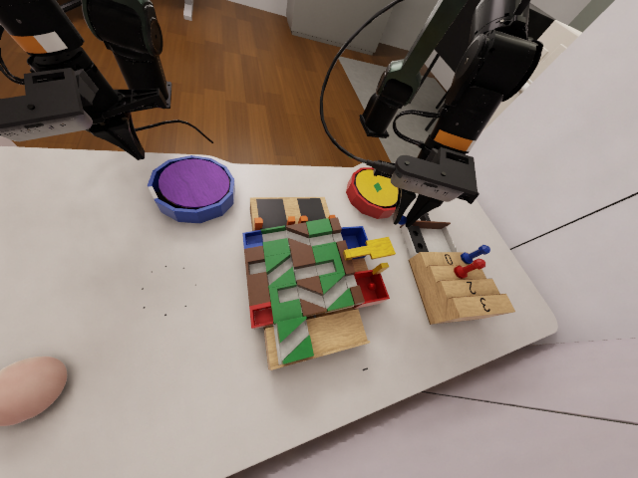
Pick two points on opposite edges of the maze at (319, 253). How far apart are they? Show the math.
True size ~ 31.9 cm
Edges: (314, 197), (329, 354)
Size in the image = sqrt((329 - 314)**2 + (354 - 197)**2) = 158 px
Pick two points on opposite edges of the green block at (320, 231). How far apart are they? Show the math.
True size ~ 5.1 cm
Edges: (318, 220), (323, 245)
Size in the image = sqrt((323 - 318)**2 + (245 - 220)**2) = 25 px
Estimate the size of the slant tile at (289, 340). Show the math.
True size ~ 5.3 cm
Edges: (276, 343), (309, 337)
Size in the image = sqrt((309 - 276)**2 + (343 - 337)**2) = 34 px
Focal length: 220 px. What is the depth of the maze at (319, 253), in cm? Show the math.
Distance from the camera = focal length * true size / size in the image = 220 * 31.9 / 158 = 44.4 cm
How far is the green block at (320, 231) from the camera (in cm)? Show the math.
Distance from the camera = focal length * true size / size in the image = 220 * 5.1 / 25 = 44.9 cm
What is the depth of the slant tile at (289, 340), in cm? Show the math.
Distance from the camera = focal length * true size / size in the image = 220 * 5.3 / 34 = 34.3 cm
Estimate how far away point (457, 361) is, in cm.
45.5
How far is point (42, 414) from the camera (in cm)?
27.2
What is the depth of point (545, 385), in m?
0.36
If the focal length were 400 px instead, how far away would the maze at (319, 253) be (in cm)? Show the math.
Distance from the camera = focal length * true size / size in the image = 400 * 31.9 / 158 = 80.8 cm
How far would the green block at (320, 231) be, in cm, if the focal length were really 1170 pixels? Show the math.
Distance from the camera = focal length * true size / size in the image = 1170 * 5.1 / 25 = 238.7 cm
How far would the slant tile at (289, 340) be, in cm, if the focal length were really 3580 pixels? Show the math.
Distance from the camera = focal length * true size / size in the image = 3580 * 5.3 / 34 = 558.1 cm
